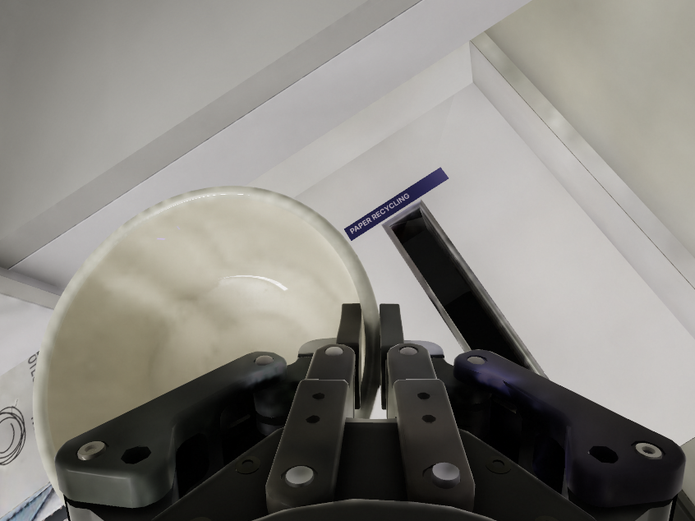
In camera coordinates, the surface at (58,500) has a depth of 75.5 cm.
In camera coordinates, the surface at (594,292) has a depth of 70.5 cm.
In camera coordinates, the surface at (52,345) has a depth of 21.0 cm.
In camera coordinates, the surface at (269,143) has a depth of 30.5 cm.
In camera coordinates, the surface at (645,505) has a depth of 10.6 cm.
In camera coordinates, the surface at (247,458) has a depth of 11.2 cm.
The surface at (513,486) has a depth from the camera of 10.2 cm.
